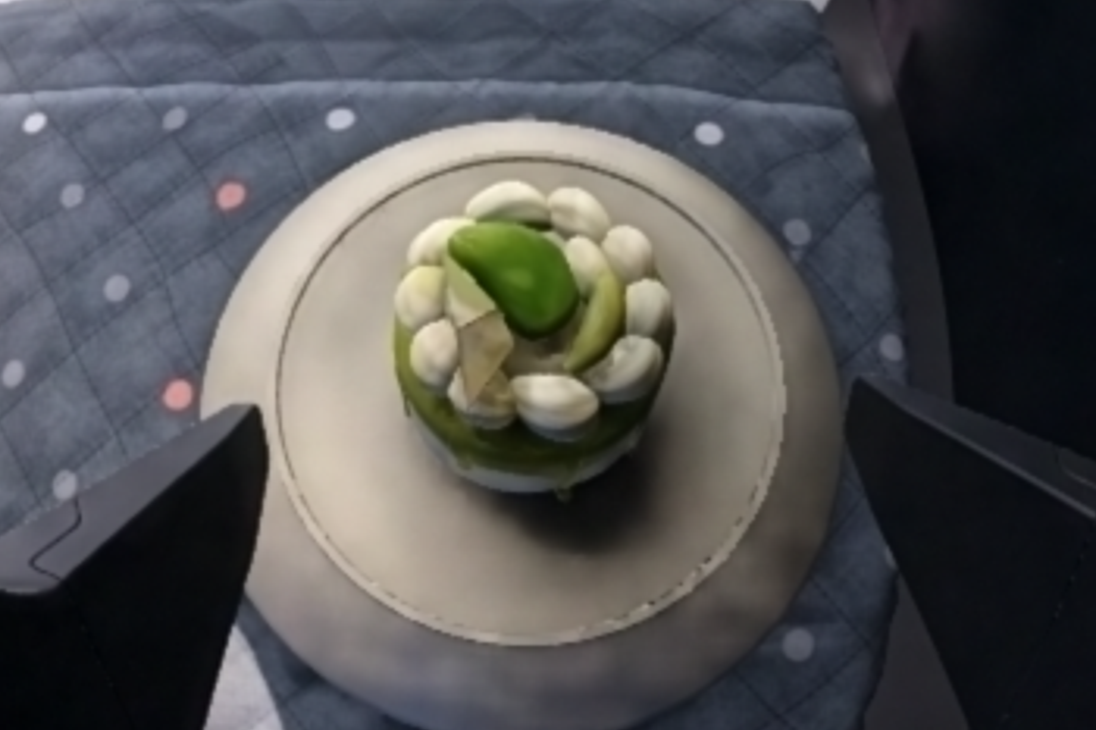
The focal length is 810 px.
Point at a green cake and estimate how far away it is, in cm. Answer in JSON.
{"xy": [521, 396], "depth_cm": 16.0}
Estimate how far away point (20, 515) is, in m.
0.225
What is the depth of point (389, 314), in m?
0.221
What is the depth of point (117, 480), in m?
0.082
